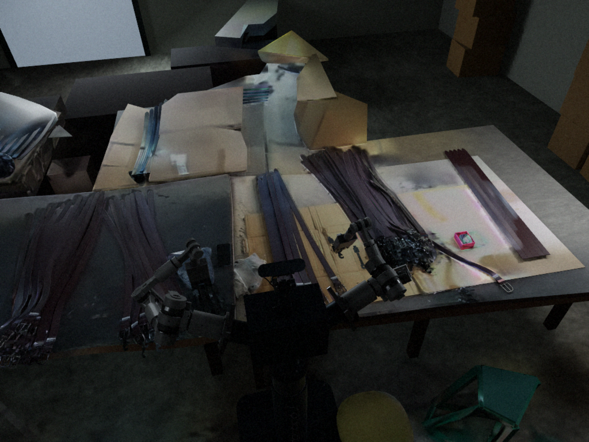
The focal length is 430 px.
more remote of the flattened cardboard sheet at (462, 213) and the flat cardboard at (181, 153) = The flat cardboard.
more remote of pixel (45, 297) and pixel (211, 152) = Pixel (211, 152).
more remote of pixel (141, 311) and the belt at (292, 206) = The belt at (292, 206).
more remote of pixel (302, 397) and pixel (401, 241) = Pixel (401, 241).
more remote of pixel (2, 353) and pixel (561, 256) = Pixel (561, 256).
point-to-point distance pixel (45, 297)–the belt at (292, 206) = 1.41 metres.
